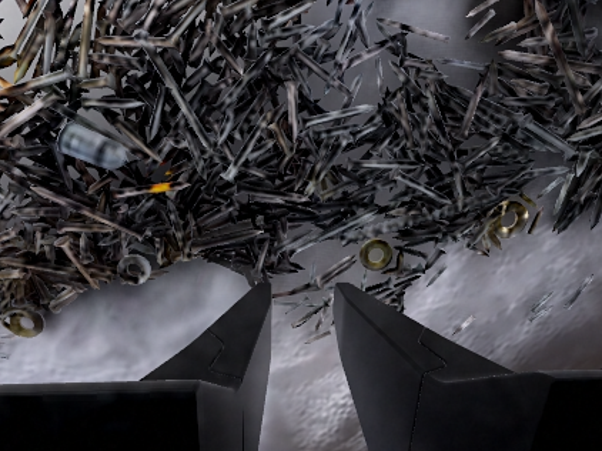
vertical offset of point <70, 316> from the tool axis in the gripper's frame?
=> down by 0.9 in
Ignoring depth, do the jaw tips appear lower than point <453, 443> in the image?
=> no
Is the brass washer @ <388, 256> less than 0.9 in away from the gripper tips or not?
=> no
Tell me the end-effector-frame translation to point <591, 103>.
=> right by 4.0 in; up by 2.2 in; forward by 1.2 in
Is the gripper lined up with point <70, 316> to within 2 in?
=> no
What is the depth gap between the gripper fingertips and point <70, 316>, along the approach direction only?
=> 1.4 in
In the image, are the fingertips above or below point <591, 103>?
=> below
